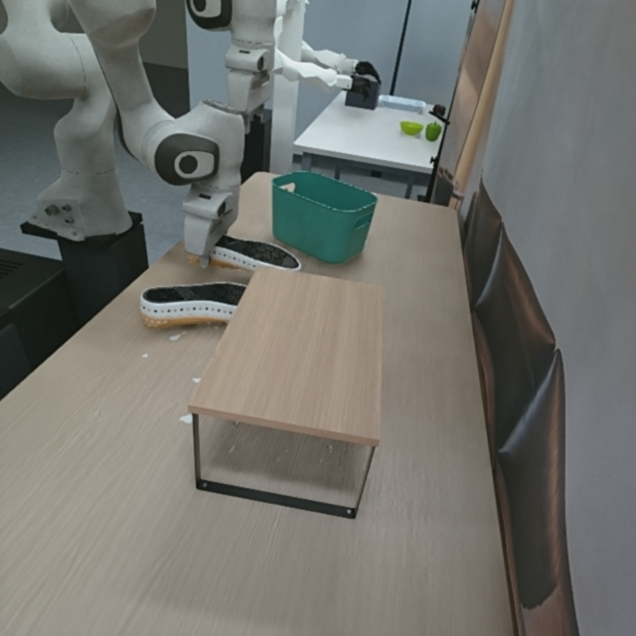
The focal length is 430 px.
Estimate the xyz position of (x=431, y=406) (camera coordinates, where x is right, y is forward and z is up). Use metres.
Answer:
(0.185, 0.705, -0.145)

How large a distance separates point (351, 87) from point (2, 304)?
199.4cm

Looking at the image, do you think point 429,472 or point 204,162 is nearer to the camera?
point 429,472

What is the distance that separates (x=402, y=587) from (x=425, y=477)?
0.152m

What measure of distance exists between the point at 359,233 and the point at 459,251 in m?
0.337

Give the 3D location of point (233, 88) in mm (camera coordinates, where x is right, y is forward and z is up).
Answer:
(-165, 843, 445)

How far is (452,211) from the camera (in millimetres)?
1438

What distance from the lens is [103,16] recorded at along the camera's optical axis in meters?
0.535

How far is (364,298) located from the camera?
63.8 centimetres

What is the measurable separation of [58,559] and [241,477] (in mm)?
211

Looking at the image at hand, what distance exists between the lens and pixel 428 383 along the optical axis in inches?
29.53

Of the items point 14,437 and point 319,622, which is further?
point 14,437

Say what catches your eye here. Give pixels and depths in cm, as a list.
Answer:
- green basket [319,226]: 99.0 cm
- small stand [331,341]: 54.9 cm
- shoe [200,296]: 77.7 cm

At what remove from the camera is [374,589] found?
473mm

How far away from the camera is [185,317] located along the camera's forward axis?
2.504 ft

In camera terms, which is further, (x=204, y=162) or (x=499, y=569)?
(x=204, y=162)

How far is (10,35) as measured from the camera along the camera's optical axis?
0.755 meters

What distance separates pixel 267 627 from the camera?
433 mm
